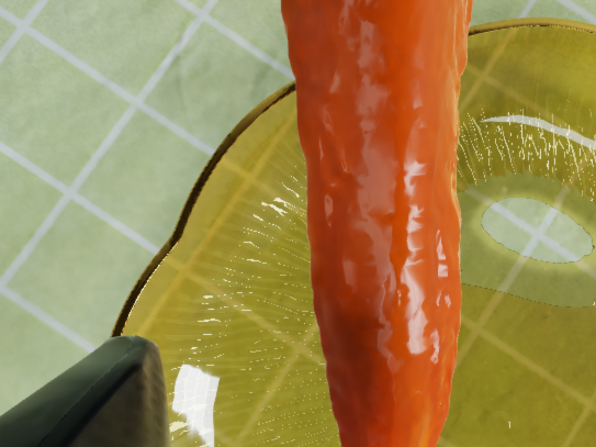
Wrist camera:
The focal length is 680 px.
the surface at (48, 1) above/below tool axis (wrist cam): up: 4 centimetres
the surface at (446, 201) offset from fingertips: right: 1 centimetre; up: 1 centimetre; forward: 4 centimetres
the surface at (141, 124) horizontal offset from tool tip: left: 7 centimetres
TCP approach offset of the surface at (48, 1): 18 centimetres
